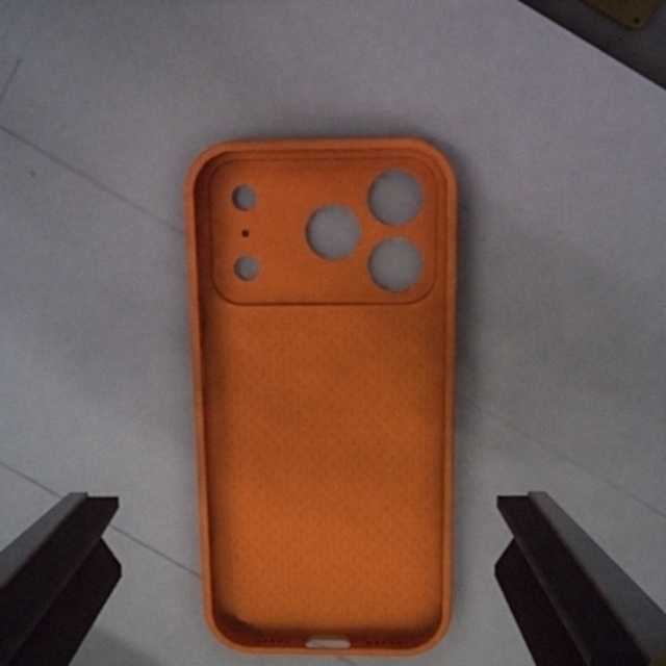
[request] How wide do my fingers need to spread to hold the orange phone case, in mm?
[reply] 74 millimetres.
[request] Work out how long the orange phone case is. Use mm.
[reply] 158 millimetres.
